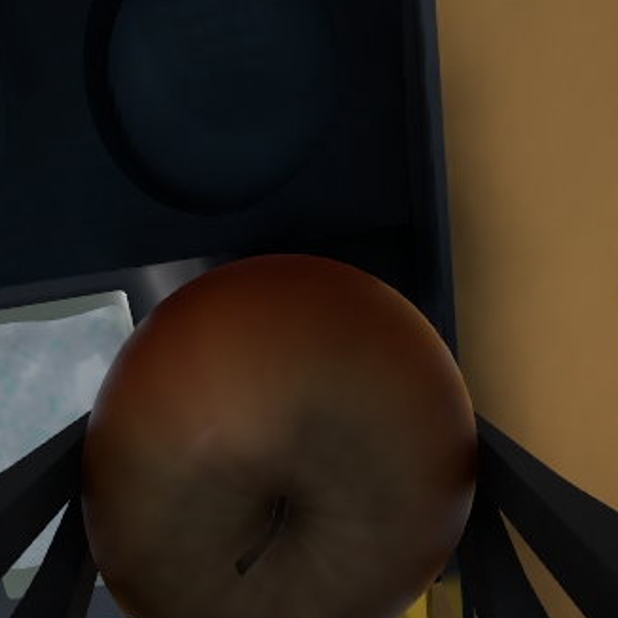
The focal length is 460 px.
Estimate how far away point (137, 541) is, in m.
0.07
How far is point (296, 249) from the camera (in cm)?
14.9
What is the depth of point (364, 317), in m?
0.08
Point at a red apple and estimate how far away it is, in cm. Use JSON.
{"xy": [254, 495], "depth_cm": 7.4}
